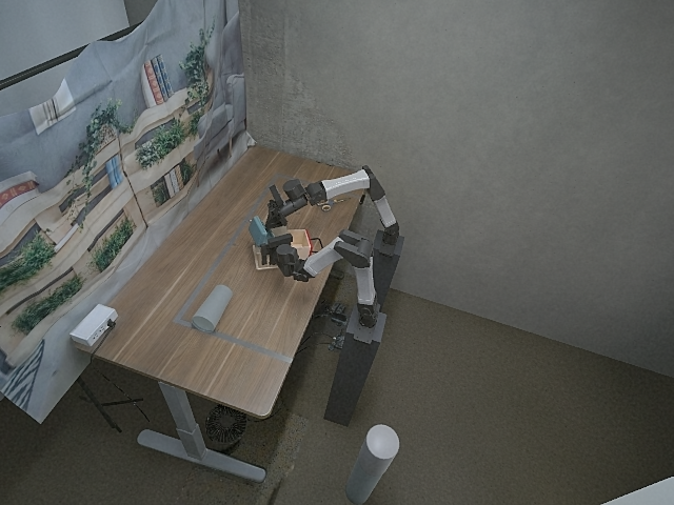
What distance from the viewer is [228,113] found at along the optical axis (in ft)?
6.56

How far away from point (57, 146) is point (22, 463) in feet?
5.43

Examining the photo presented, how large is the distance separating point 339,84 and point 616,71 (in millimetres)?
1205

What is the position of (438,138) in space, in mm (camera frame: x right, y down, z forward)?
(524, -589, 2028)

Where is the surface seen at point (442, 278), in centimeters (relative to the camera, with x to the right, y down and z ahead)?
(71.3, 17.4, 264.8)

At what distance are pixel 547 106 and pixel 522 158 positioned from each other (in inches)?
10.44

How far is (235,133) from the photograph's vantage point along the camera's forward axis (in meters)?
2.15

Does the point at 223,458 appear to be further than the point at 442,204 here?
No

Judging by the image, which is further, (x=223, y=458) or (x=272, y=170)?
(x=272, y=170)

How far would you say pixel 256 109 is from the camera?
2.23 metres

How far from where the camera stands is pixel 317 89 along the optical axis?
2.05 m

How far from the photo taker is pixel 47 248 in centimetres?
114.0

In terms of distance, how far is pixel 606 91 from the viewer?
66.01 inches

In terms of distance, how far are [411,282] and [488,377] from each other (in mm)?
772

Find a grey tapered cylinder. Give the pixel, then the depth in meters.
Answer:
[220,291], 1.497 meters

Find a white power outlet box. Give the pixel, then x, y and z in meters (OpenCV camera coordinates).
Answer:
(88, 334), at (-0.845, 0.278, 1.340)

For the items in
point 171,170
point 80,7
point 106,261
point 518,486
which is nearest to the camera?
point 106,261

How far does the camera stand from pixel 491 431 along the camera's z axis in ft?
7.29

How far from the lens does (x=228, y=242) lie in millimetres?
1785
